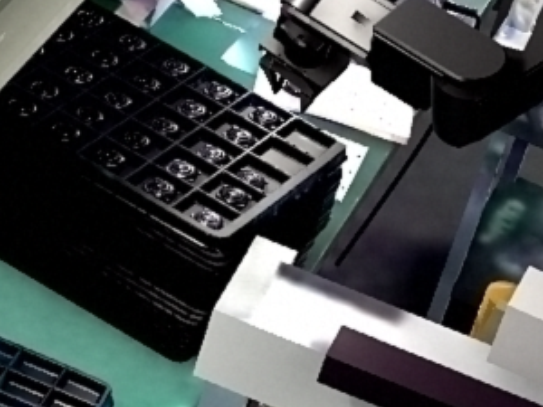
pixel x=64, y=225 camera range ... 4.07 m
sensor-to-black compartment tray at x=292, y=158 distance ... 4.17 m
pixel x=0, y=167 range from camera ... 4.08 m
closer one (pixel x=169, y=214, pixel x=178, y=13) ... pixel x=169, y=214
